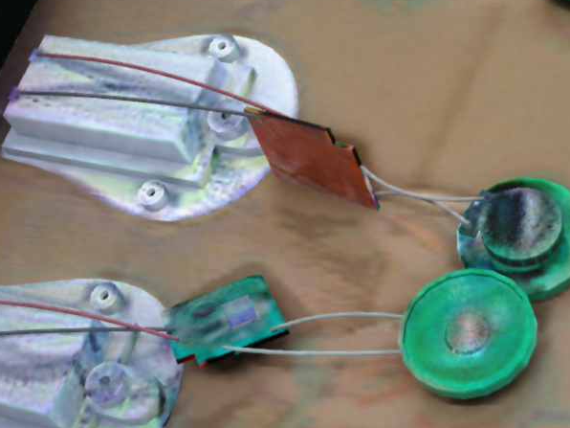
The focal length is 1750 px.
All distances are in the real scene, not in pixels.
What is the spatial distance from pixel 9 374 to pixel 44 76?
87 millimetres

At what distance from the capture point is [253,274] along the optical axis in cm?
40.7

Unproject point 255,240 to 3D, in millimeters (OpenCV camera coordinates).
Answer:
(-7, 6, 412)

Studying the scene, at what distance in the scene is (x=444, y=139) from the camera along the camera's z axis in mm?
408

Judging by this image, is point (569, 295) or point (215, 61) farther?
point (215, 61)

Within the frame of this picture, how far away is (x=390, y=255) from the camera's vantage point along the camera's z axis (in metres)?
0.40

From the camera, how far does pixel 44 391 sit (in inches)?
15.52

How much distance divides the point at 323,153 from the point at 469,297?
0.05 metres

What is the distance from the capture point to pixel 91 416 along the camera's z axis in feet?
1.30

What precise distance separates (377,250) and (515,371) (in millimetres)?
54

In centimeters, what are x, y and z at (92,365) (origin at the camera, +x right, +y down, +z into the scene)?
(-4.4, 3.5, 40.1)

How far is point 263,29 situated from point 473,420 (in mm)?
130

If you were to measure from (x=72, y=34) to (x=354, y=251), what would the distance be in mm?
118

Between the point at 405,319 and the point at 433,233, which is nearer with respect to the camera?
the point at 405,319

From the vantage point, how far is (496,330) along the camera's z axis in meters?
0.36

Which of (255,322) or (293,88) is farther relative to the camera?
(293,88)

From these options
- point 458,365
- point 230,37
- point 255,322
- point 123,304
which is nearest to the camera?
point 458,365

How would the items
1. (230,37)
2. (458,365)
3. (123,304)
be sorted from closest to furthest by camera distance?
(458,365) → (123,304) → (230,37)

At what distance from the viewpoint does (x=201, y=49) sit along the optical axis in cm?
45.1

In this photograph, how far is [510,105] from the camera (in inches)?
15.97

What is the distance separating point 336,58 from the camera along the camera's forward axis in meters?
0.43

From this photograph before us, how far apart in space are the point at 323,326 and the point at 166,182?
64 millimetres

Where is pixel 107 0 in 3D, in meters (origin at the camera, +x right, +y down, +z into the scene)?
(-0.048, -0.058, 0.475)
